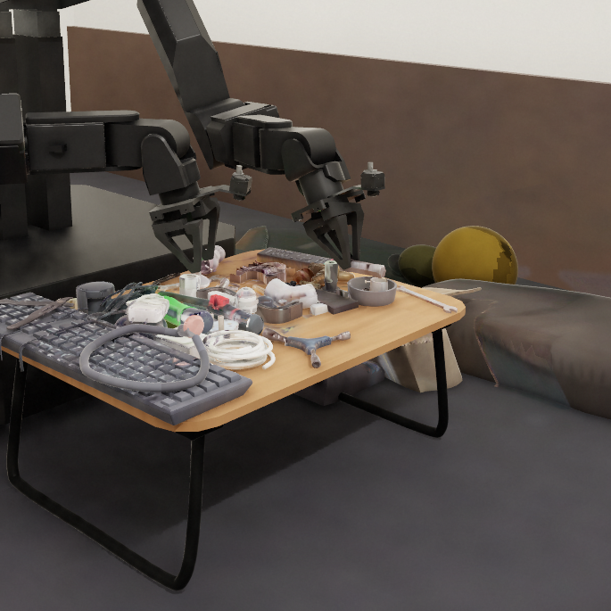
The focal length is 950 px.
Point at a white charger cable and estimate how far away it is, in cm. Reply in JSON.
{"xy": [156, 311], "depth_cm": 123.3}
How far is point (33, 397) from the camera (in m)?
1.491
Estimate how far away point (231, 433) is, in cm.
153.2
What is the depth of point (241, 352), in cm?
116.9
